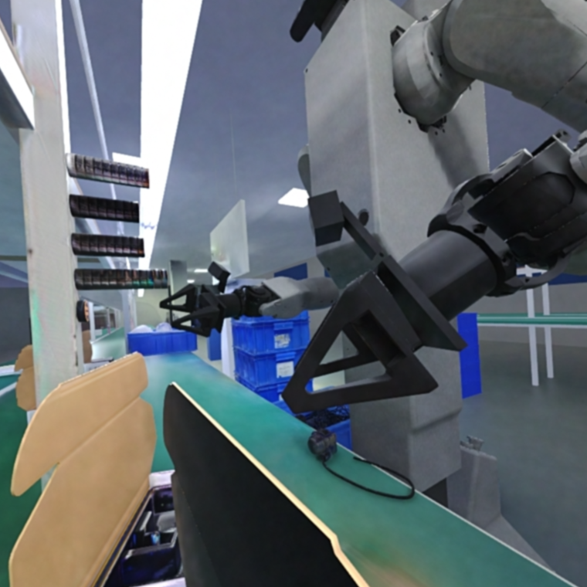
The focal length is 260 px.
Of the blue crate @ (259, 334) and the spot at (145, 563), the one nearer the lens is the spot at (145, 563).
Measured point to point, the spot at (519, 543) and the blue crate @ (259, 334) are 44 in apart.
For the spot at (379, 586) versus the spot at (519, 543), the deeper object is the spot at (519, 543).
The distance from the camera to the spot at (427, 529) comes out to 12 in.
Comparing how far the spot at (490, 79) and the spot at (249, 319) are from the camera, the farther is the spot at (249, 319).
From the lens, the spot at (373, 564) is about 11 in away.
